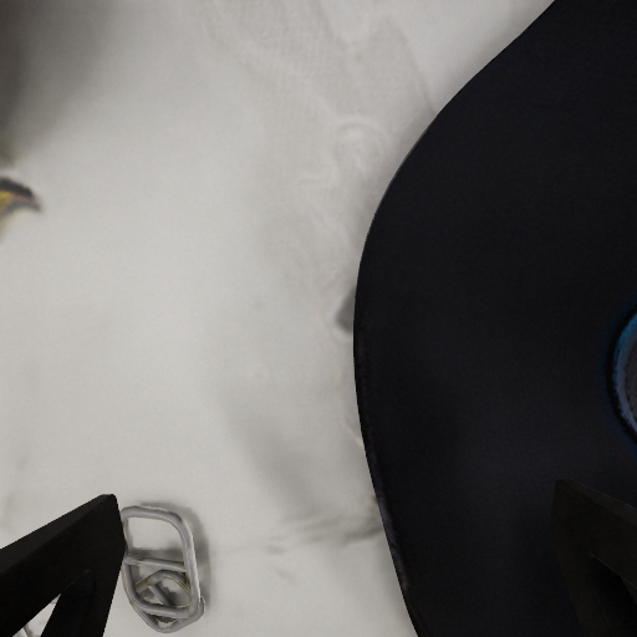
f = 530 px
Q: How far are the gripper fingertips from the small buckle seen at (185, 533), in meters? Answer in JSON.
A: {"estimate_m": 0.058}
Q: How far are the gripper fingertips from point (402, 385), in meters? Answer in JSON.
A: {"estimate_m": 0.035}
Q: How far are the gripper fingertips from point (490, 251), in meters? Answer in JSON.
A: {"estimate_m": 0.064}
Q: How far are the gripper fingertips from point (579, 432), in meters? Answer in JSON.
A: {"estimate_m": 0.065}
